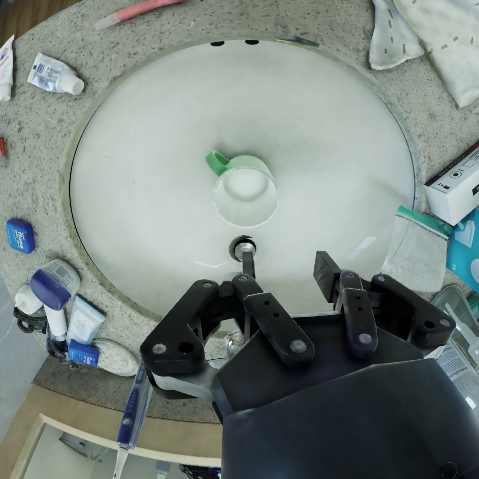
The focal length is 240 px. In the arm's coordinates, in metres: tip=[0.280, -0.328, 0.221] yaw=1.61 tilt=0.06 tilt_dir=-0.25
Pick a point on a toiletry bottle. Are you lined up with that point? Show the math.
Toiletry bottle: at (58, 284)
Where the gripper would land: (265, 204)
Offset right in the image: about -0.245 m
Offset up in the image: about -0.050 m
Image right, in the arm's axes = (cos(yaw), sin(yaw)) = (cos(1.61), sin(1.61)) = (-0.039, 0.999)
Image up, in the arm's axes = (-sin(yaw), cos(yaw)) = (-0.999, -0.039)
Move = offset right * image right + offset up * image up = -0.245 * (-0.039, 0.999) + (-0.050) * (-0.999, -0.039) = (0.060, -0.243) m
Goal = tip + move = (0.280, -0.328) + (0.060, -0.243) = (0.340, -0.571) m
Distance to move = sqrt(0.060^2 + (-0.243)^2) = 0.250 m
Lined up (within 0.02 m)? 0.250 >= 0.02, so no
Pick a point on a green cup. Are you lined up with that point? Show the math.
Green cup: at (235, 188)
Where the gripper would land: (265, 204)
Offset right in the image: about -0.041 m
Offset up in the image: about 0.013 m
Image right, in the arm's axes = (cos(yaw), sin(yaw)) = (cos(1.61), sin(1.61)) = (-0.039, 0.999)
Image up, in the arm's axes = (-sin(yaw), cos(yaw)) = (-0.999, -0.039)
Move = offset right * image right + offset up * image up = -0.041 * (-0.039, 0.999) + 0.013 * (-0.999, -0.039) = (-0.011, -0.041) m
Goal = tip + move = (0.280, -0.328) + (-0.011, -0.041) = (0.269, -0.369) m
Distance to move = sqrt((-0.011)^2 + (-0.041)^2) = 0.042 m
Lined up (within 0.02 m)? 0.042 >= 0.02, so no
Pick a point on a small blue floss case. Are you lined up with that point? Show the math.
Small blue floss case: at (24, 242)
Where the gripper would land: (265, 204)
Offset right in the image: about -0.317 m
Offset up in the image: about -0.009 m
Image right, in the arm's axes = (cos(yaw), sin(yaw)) = (cos(1.61), sin(1.61)) = (-0.039, 0.999)
Image up, in the arm's axes = (-sin(yaw), cos(yaw)) = (-0.999, -0.039)
Move = offset right * image right + offset up * image up = -0.317 * (-0.039, 0.999) + (-0.009) * (-0.999, -0.039) = (0.021, -0.316) m
Goal = tip + move = (0.280, -0.328) + (0.021, -0.316) = (0.301, -0.644) m
Distance to move = sqrt(0.021^2 + (-0.316)^2) = 0.317 m
Lined up (within 0.02 m)? 0.317 >= 0.02, so no
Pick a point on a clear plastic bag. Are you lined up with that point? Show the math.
Clear plastic bag: at (418, 234)
Where the gripper would land: (265, 204)
Offset right in the image: about 0.178 m
Offset up in the image: about -0.005 m
Image right, in the arm's axes = (cos(yaw), sin(yaw)) = (cos(1.61), sin(1.61)) = (-0.039, 0.999)
Image up, in the arm's axes = (-sin(yaw), cos(yaw)) = (-0.999, -0.039)
Move = offset right * image right + offset up * image up = 0.178 * (-0.039, 0.999) + (-0.005) * (-0.999, -0.039) = (-0.002, 0.178) m
Goal = tip + move = (0.280, -0.328) + (-0.002, 0.178) = (0.278, -0.150) m
Distance to move = sqrt((-0.002)^2 + 0.178^2) = 0.178 m
Lined up (within 0.02 m)? 0.178 >= 0.02, so no
